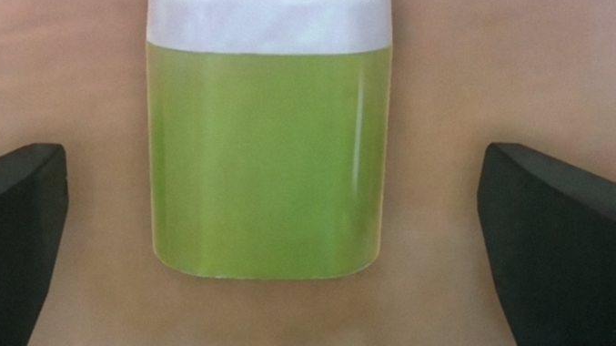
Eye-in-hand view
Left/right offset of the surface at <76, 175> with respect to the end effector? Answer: left: 3.0 centimeters
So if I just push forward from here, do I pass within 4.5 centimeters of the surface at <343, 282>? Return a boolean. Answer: true
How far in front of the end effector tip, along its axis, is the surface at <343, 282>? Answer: 0.8 centimeters
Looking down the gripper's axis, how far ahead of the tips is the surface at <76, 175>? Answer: 1.2 centimeters
